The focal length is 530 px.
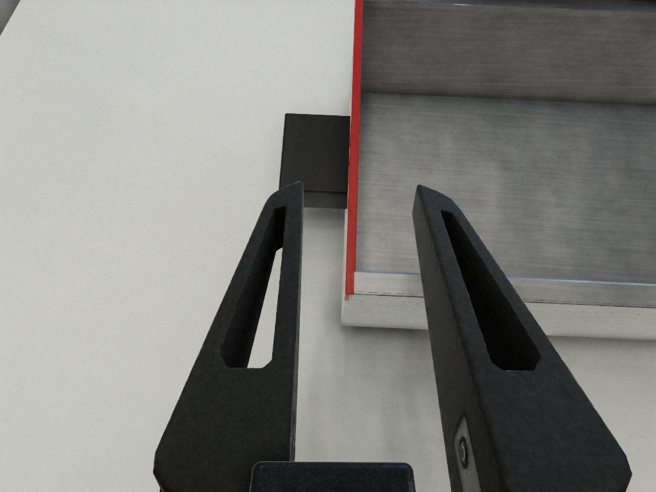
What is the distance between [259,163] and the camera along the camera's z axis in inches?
10.14

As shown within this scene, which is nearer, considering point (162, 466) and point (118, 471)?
point (162, 466)

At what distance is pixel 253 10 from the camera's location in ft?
0.953

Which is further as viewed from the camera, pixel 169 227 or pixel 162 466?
pixel 169 227

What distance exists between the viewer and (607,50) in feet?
0.764

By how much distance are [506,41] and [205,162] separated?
149 millimetres

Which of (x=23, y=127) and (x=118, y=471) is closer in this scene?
(x=118, y=471)

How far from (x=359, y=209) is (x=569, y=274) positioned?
3.90 inches

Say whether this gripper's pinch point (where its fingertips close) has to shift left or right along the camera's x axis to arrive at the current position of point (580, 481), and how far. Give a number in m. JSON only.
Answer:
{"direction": "right", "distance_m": 0.023}

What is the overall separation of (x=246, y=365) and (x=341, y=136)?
13.2cm

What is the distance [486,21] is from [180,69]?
0.507 ft

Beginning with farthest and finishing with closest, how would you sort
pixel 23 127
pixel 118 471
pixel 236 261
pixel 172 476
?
pixel 23 127
pixel 236 261
pixel 118 471
pixel 172 476

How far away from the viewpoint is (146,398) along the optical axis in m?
0.219

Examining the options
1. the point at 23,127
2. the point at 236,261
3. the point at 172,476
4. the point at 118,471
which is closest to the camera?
the point at 172,476

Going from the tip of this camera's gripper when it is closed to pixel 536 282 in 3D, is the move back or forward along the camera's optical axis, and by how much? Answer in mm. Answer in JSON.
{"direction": "forward", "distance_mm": 39}

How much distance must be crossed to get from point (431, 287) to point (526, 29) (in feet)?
0.548

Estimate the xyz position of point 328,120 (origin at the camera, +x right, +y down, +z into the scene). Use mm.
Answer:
(0, -51, 215)

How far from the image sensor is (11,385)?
220 mm

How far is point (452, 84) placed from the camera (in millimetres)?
259

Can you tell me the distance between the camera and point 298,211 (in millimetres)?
111

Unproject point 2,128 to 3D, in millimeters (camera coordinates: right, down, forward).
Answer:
(-162, -59, 262)

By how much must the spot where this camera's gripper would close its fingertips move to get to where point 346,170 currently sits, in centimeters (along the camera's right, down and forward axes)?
(0.0, -2.1, 8.4)

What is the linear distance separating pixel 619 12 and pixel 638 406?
0.531 feet

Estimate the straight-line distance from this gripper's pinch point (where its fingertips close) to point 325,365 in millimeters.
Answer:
118

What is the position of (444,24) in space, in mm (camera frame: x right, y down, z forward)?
(49, -94, 222)

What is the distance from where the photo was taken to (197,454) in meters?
0.066

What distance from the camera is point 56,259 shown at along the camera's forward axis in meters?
0.239
